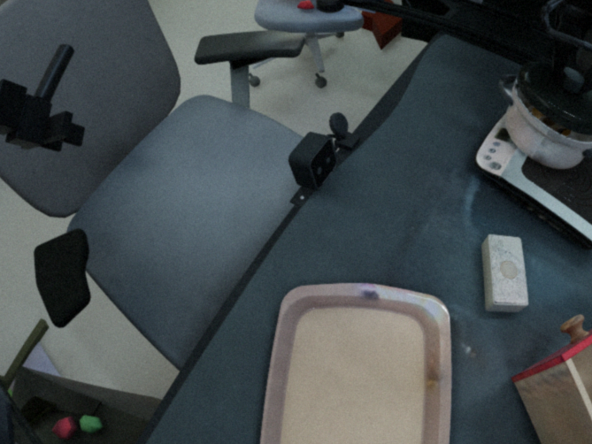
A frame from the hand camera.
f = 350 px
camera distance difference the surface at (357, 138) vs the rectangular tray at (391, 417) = 15.5 cm.
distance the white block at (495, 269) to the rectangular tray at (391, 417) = 16.2 cm.
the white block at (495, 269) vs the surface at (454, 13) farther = The surface at (454, 13).
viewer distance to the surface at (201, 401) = 27.5 cm.
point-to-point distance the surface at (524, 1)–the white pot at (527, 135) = 49.4 cm.
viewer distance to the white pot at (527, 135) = 30.4 cm.
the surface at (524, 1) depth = 52.7 cm.
